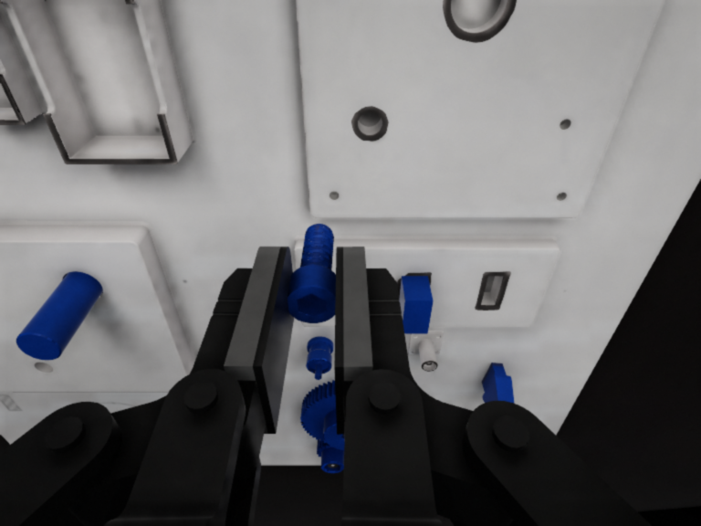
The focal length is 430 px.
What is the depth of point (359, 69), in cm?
14.2
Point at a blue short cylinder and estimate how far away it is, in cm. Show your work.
Location: (55, 323)
Edge pixels: (44, 303), (77, 329)
Apparent span = √((77 − 44)² + (329 − 303)²) = 42 px
Real span ≈ 1.6 cm
Depth = focal length × real span / apparent span = 430 × 1.6 / 42 = 16.4 cm
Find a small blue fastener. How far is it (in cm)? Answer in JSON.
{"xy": [319, 284], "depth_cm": 10.0}
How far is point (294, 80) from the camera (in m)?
0.15
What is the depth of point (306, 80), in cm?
14.4
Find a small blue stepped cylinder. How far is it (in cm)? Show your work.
Location: (316, 366)
Edge pixels: (318, 379), (320, 336)
Apparent span = √((320 − 318)² + (379 − 336)²) = 43 px
Real span ≈ 2.3 cm
Depth = focal length × real span / apparent span = 430 × 2.3 / 43 = 23.0 cm
